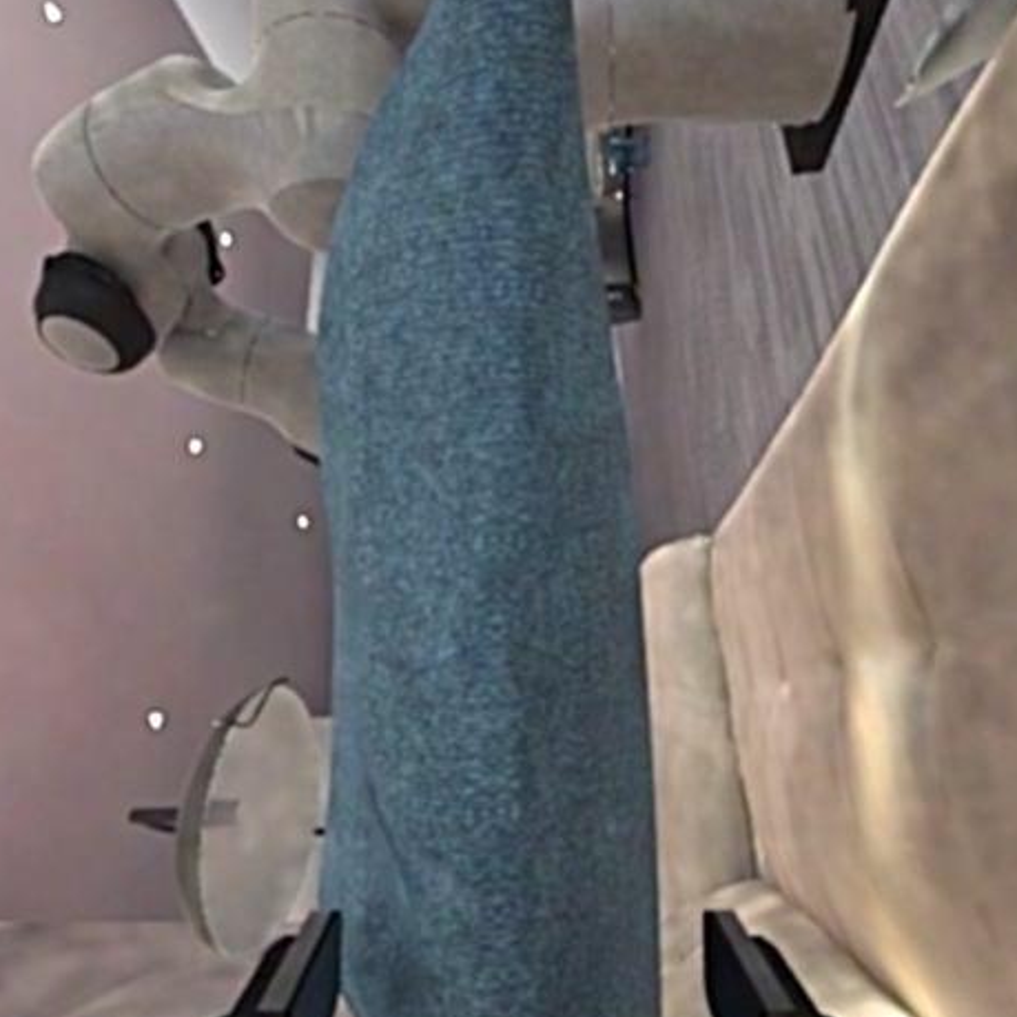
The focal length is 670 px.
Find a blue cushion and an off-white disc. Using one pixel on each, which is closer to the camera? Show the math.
Blue cushion: pixel (508, 885), depth ≈ 13.6 cm
Off-white disc: pixel (251, 816), depth ≈ 119.3 cm
Depths: 13.6 < 119.3
Answer: blue cushion
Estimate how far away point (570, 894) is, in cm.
15.0
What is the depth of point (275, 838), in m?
1.217
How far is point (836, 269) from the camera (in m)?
1.566
